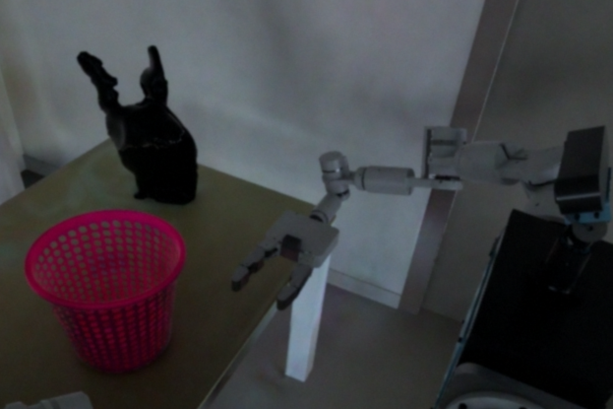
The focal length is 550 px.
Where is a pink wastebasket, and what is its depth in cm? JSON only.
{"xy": [113, 329], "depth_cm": 104.2}
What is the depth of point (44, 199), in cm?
152.4
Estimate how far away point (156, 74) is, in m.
1.346
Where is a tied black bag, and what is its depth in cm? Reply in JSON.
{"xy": [166, 167], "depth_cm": 151.3}
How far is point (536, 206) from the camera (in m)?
0.967
